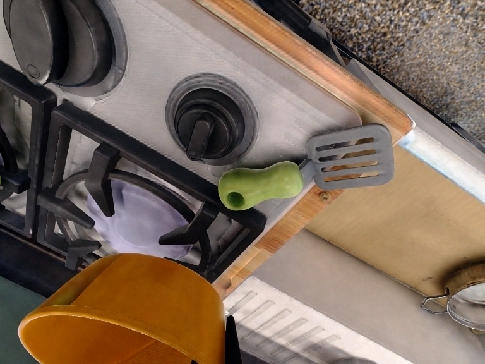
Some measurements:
In the tool frame, the up-or-down offset from the tool line to the stove knob at pixel (195, 116) is 9cm up.
The silver metal pot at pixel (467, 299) lies at roughly 32cm from the camera.
For the fingertips to be even with the stove knob at pixel (195, 116), the arm must advance 3cm.
The horizontal offset in the image from the tool tip to the silver metal pot is 28cm to the right.
Compared with the jaws, the stove knob at pixel (195, 116) is off to the left.
